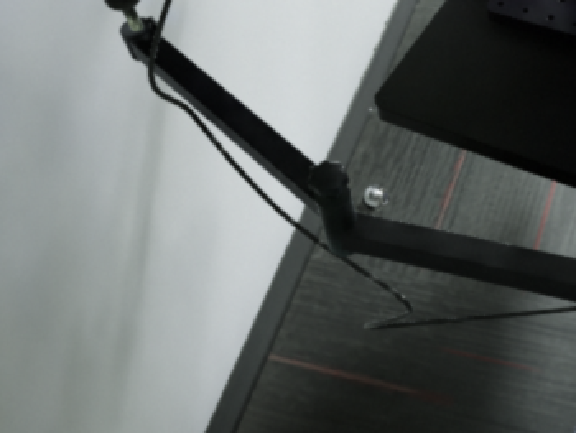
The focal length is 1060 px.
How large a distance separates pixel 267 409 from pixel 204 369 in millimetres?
203

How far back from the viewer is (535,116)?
916 mm

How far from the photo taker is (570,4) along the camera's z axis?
972 mm

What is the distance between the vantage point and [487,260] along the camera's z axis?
644 mm

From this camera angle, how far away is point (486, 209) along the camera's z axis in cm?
192.4

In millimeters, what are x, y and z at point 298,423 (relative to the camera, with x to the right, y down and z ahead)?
(18, 340, 1734)

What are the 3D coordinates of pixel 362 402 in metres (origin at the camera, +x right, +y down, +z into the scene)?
(0.123, 0.306, 1.735)

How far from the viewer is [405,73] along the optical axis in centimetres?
97.8

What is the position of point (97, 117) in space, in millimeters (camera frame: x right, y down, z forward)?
(-216, -112, 1206)

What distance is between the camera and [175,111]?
1374 mm

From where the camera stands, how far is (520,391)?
169.3cm

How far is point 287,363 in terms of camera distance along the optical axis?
180.8 cm

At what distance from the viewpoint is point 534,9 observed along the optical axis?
3.208ft
